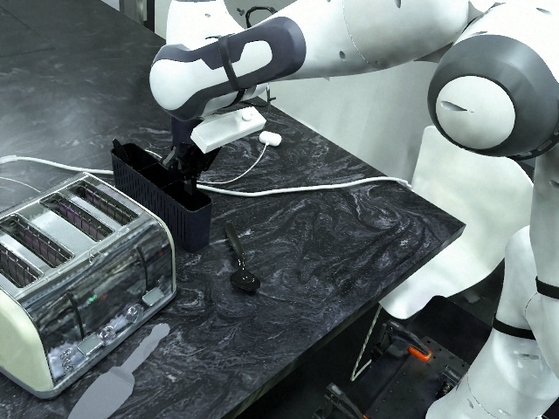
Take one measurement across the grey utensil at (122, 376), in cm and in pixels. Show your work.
Actual size ≈ 4.7 cm
Edge pixels: (112, 366), (133, 387)
Apparent size = sqrt((133 - 112)^2 + (387 - 366)^2) = 30 px
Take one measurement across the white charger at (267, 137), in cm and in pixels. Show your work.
Actual size ≈ 5.7 cm
Edge pixels: (259, 136), (280, 141)
Apparent size = sqrt((280 - 259)^2 + (141 - 136)^2) = 22 px
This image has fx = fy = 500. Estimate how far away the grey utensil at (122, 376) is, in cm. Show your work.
Distance = focal length * actual size / apparent size = 500 * 4.7 / 30 = 78.3 cm
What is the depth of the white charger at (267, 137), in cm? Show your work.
Distance = focal length * actual size / apparent size = 500 * 5.7 / 22 = 129.5 cm
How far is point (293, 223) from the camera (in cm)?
111.3
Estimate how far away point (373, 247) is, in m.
1.090
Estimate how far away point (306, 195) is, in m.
1.202
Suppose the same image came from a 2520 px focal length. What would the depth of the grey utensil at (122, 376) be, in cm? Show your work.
Distance = focal length * actual size / apparent size = 2520 * 4.7 / 30 = 394.8 cm
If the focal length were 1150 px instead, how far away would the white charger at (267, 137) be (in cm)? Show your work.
Distance = focal length * actual size / apparent size = 1150 * 5.7 / 22 = 298.0 cm
